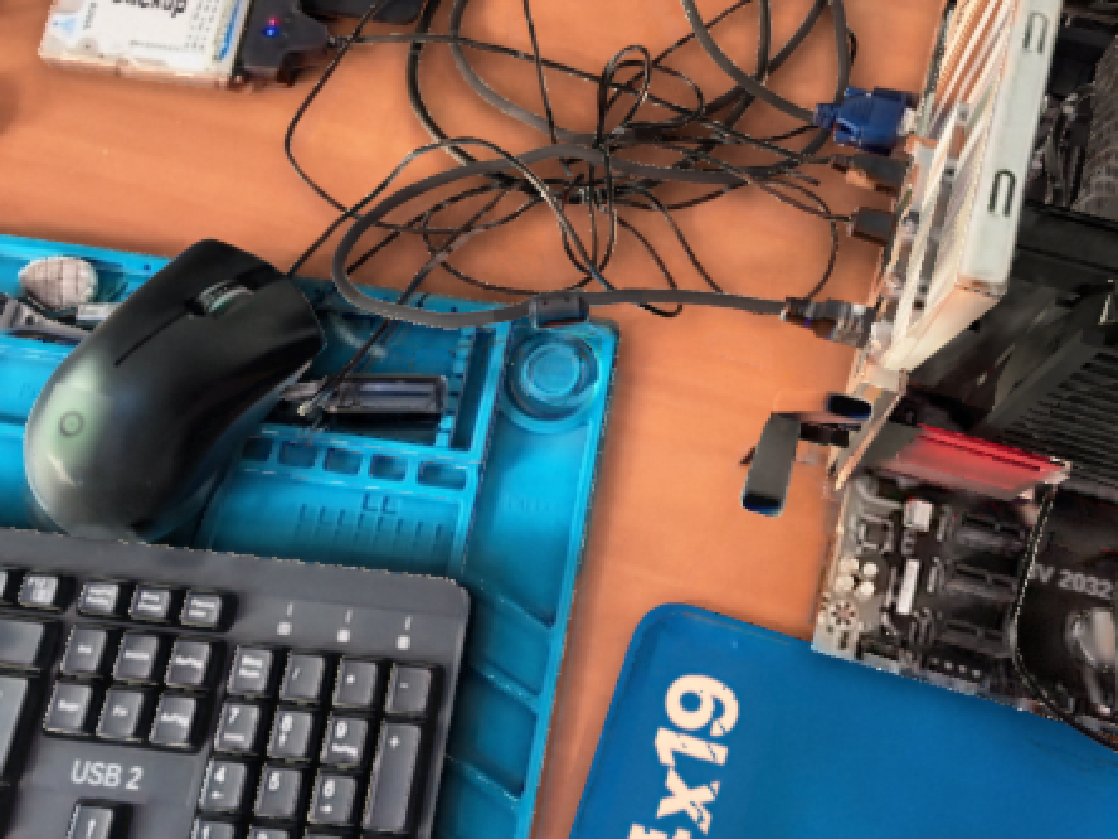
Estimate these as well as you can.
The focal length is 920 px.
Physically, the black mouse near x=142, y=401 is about 12.4 centimetres in length.
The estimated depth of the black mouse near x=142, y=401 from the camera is 33.2 centimetres.
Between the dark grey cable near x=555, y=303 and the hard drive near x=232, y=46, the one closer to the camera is the dark grey cable.
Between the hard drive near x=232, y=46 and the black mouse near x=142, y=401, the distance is 19.4 centimetres.
